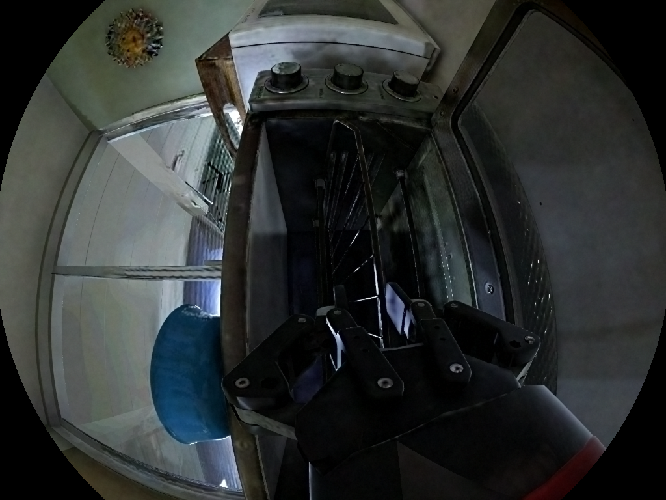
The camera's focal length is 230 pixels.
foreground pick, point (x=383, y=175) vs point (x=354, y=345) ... Point (x=354, y=345)
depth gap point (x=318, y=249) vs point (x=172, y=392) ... 11.2 inches
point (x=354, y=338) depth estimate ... 3.5 inches
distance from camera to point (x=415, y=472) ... 0.9 inches
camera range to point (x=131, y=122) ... 31.0 inches
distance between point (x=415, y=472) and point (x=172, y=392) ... 5.4 inches
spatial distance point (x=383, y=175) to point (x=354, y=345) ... 9.7 inches
